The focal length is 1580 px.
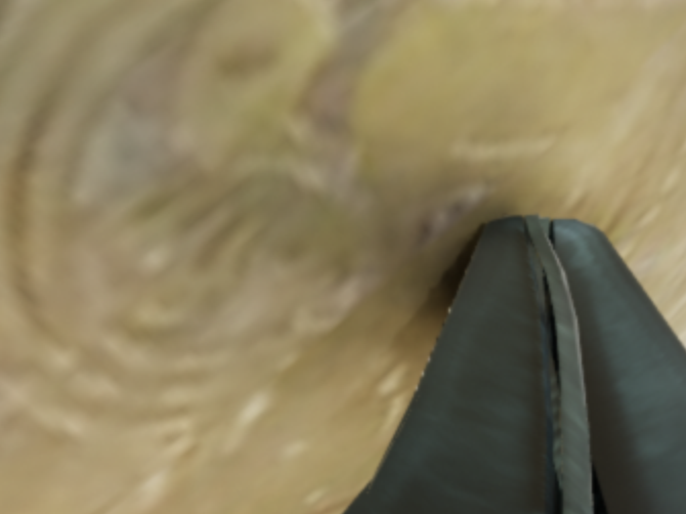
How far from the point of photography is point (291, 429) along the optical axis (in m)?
0.099

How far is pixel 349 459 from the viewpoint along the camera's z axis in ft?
0.348

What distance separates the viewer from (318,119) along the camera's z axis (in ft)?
0.271

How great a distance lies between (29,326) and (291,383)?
20 mm

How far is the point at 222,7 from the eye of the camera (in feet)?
0.247

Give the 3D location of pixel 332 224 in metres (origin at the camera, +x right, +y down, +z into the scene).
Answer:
(-0.001, -0.002, 0.088)

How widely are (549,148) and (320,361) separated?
1.9 centimetres

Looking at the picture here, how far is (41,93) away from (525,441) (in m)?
0.027

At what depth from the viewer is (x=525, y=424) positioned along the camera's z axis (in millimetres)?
69

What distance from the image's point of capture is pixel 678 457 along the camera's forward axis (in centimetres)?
6.7

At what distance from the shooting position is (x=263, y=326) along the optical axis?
3.56 inches

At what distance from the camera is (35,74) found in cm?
7.3

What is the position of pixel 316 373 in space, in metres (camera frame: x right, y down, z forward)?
(-0.002, 0.007, 0.096)

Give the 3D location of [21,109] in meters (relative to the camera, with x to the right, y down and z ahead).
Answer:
(-0.015, -0.007, 0.073)

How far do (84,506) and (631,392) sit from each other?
0.115 ft

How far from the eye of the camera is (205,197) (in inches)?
3.22
